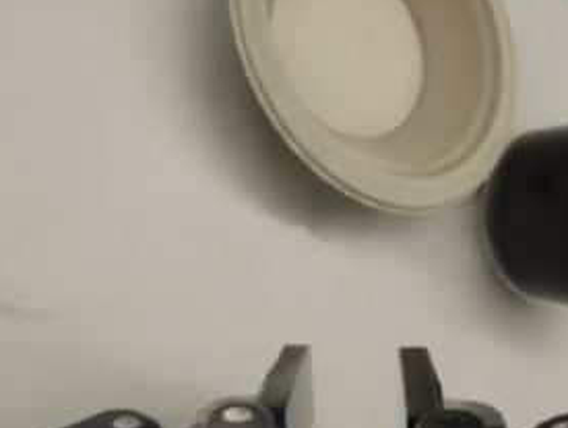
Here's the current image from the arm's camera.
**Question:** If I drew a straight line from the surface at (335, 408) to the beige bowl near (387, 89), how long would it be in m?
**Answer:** 0.148 meters.

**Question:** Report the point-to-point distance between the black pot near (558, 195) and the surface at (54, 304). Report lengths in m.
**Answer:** 0.220 meters.

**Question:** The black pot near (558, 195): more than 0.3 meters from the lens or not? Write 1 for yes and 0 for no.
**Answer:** 0

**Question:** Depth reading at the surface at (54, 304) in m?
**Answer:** 0.160 meters.

